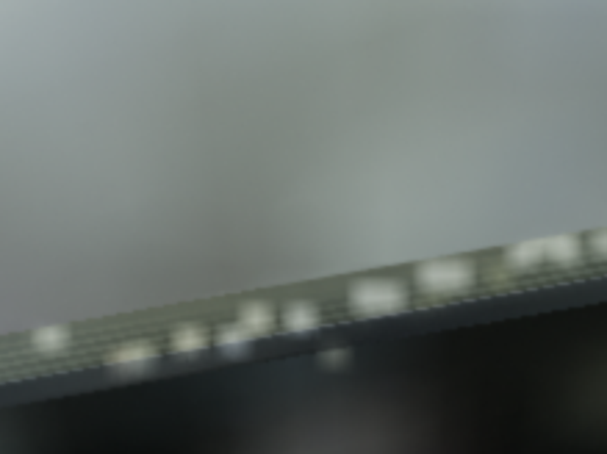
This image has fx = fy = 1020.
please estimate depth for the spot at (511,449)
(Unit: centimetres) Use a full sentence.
Looking through the camera, the spot at (511,449) is about 55.4 centimeters away.
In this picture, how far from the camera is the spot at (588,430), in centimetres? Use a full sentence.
Measured from the camera, the spot at (588,430) is 55.7 centimeters away.
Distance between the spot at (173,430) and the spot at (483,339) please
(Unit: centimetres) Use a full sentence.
Between the spot at (173,430) and the spot at (483,339), the distance is 15.4 centimeters.
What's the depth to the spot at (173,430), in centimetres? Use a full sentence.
Relative to the camera, the spot at (173,430) sits at a depth of 49.3 centimeters.
